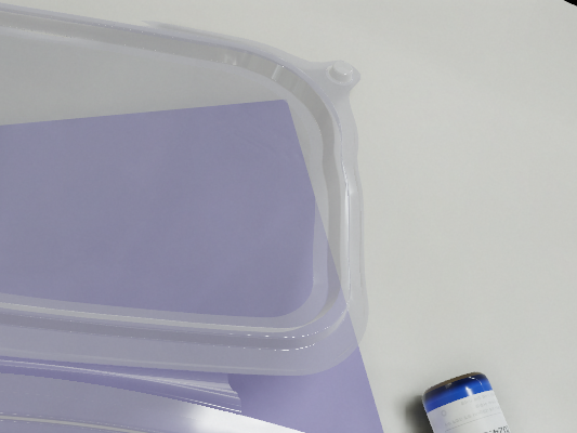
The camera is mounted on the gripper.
- the spot at <429, 55> depth (cm): 35.1
- the spot at <484, 226> distance from the spot at <488, 354> (cm): 5.4
- depth of the spot at <488, 354> (cm): 29.3
